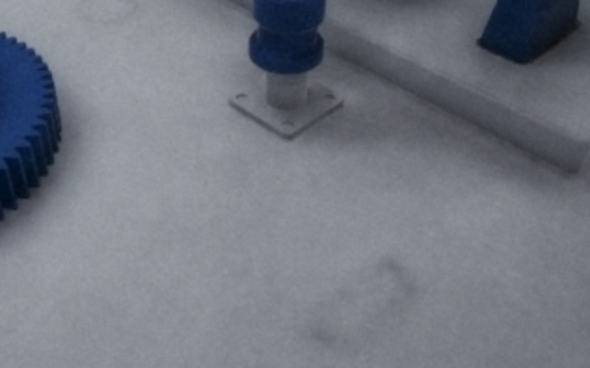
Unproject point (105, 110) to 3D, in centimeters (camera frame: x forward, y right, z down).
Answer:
(14.7, -3.9, -1.5)

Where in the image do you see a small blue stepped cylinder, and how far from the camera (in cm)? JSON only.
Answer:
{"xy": [283, 45], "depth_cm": 13.5}

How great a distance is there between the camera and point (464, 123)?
0.489 feet

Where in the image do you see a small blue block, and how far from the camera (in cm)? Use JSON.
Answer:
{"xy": [529, 8], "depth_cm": 14.7}

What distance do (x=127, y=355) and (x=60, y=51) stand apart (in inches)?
3.30

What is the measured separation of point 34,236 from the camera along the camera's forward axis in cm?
12.0

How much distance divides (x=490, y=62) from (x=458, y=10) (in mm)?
20

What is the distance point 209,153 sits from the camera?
13.9 centimetres

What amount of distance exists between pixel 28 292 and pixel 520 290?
7.6cm

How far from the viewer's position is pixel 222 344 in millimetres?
108

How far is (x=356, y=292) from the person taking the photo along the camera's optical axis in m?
0.117

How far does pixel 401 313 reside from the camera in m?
0.115

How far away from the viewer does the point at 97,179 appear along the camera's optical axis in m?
0.132

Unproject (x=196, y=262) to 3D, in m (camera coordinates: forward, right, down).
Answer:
(0.119, -0.016, 0.013)

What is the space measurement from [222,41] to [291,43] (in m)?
0.037

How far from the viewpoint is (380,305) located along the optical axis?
11.6cm
